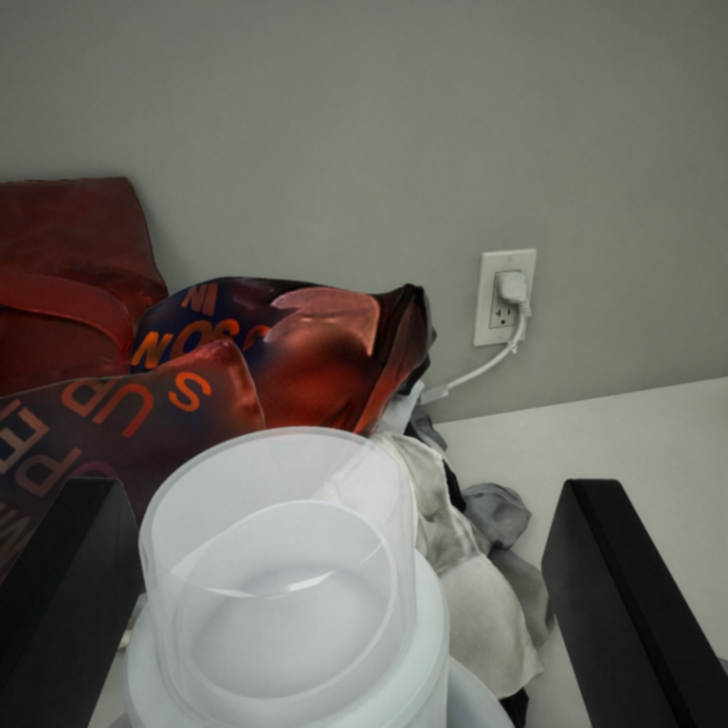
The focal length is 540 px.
> Distance between the white wall plug located at (507, 287) and the white power cord located at (434, 395) please
~14.9 centimeters
> distance from camera to the surface at (474, 511)?
~49.7 centimeters
> how far away is the white wall plug located at (507, 287) from the camera in this shot
~61.3 centimeters
> What distance separates the grey sock located at (504, 521) from the camera?
~47.3 centimeters
> Say whether the white power cord located at (434, 395) is located less than 82 centimeters from the camera that shot this. True or false?
true
> Next, the distance between the surface at (129, 125) and the grey sock located at (504, 521).
~47.4 centimeters
